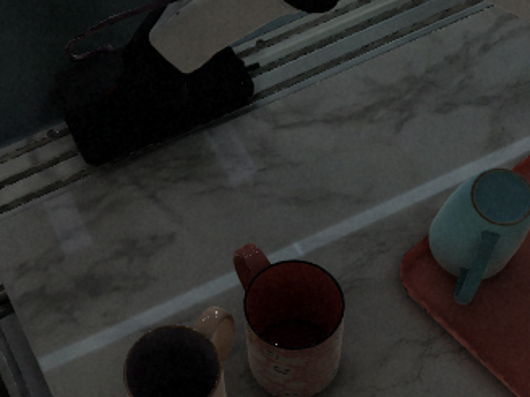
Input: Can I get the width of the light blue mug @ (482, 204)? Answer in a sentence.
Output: For the light blue mug @ (482, 204), the width is 8.1 cm.
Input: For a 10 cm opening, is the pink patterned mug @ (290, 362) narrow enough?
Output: yep
